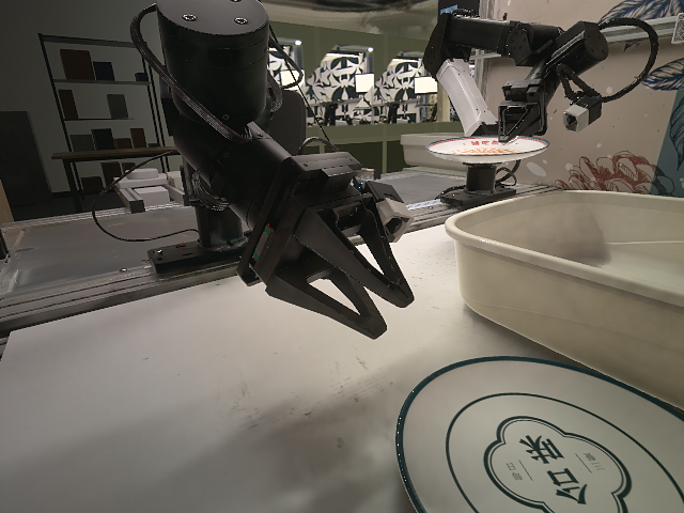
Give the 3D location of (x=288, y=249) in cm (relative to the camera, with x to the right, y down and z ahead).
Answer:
(-3.3, -0.4, 23.3)

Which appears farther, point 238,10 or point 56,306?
point 56,306

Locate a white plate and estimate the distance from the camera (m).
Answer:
(449, 151), 0.621 m

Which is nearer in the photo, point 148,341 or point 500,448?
point 500,448

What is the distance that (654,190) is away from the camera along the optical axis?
0.863 meters

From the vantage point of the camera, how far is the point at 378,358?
1.052 feet

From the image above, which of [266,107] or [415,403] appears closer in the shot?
[415,403]

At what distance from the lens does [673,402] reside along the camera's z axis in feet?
0.811

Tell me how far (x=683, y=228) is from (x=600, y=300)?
0.305 meters

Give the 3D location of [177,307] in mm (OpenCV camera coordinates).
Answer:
(-183, 57, 422)

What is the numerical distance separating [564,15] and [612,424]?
1.071m

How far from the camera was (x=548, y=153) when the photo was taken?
3.413 ft

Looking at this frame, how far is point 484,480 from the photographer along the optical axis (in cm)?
20.4

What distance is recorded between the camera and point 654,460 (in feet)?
0.697

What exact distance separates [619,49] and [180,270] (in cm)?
105.0

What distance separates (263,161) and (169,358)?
0.199 m

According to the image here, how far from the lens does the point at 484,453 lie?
0.723 ft

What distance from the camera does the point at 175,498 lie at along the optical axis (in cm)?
20.6
